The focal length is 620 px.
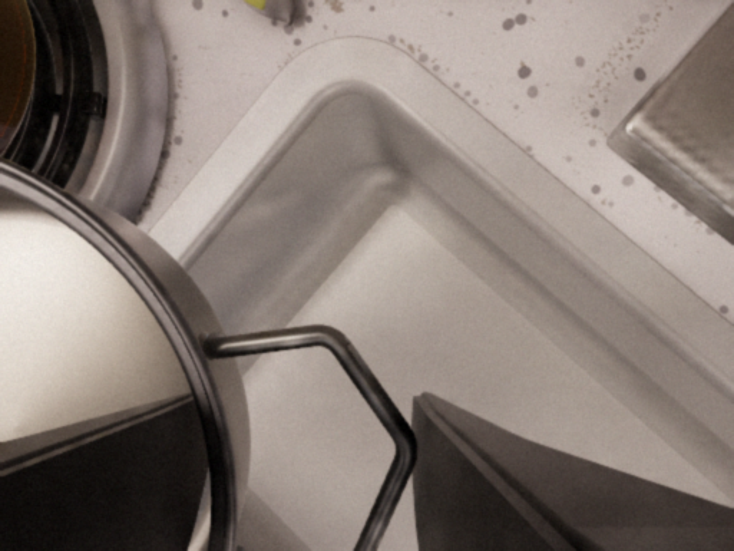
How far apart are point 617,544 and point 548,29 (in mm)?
159

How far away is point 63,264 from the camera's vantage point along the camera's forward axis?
0.110m

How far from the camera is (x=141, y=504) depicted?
6.7 centimetres

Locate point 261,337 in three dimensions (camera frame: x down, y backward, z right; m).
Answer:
(0.008, -0.083, -0.014)

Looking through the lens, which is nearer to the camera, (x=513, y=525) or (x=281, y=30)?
(x=513, y=525)

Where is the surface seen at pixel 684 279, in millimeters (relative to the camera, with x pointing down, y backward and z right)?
(1, -156, 80)

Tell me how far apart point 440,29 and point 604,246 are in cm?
7.2

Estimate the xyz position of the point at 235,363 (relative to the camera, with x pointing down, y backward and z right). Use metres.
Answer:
(0.015, -0.102, -0.022)

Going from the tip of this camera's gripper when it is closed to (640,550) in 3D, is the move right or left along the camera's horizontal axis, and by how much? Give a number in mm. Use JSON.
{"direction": "right", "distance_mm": 21}

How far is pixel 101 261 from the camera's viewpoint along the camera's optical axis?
109mm

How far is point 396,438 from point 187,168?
0.402 feet

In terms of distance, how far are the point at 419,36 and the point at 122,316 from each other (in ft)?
0.358

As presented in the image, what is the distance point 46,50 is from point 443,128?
11.0 cm

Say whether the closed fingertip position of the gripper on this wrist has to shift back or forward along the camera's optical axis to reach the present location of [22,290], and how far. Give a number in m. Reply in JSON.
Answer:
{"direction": "forward", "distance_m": 0.018}

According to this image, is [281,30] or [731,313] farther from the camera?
[281,30]

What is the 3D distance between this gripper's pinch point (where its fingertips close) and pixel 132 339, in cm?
3.8

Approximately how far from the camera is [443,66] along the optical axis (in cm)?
16.6

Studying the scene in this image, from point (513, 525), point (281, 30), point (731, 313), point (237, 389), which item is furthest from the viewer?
point (281, 30)

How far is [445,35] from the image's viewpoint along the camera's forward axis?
166 millimetres

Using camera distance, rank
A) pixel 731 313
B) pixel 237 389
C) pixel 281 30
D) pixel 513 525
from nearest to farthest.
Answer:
pixel 513 525, pixel 237 389, pixel 731 313, pixel 281 30

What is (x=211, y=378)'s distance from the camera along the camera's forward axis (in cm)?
7.9

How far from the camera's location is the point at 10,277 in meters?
0.111

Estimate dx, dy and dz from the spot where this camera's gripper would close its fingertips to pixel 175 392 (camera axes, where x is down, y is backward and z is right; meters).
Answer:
(0.000, -0.017, -0.024)

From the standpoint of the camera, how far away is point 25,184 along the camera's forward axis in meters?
0.081

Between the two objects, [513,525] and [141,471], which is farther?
[141,471]

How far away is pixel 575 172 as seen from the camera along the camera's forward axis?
0.160 metres

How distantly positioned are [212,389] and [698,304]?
12.6cm
